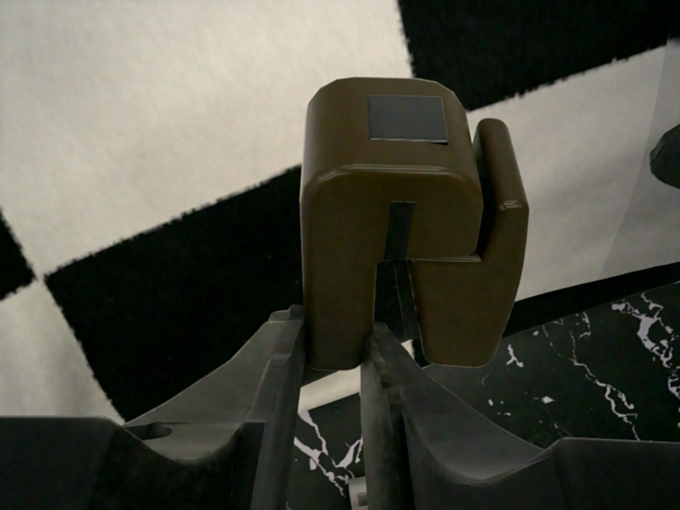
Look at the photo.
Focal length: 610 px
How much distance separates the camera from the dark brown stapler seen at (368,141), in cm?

About 9.7 cm.

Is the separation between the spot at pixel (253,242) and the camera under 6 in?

No.

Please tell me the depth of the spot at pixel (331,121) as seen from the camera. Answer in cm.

About 10.1 cm.

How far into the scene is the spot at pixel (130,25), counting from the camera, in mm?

About 176 mm.

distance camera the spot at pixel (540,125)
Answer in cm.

About 20.8 cm.

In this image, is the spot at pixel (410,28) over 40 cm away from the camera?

No.

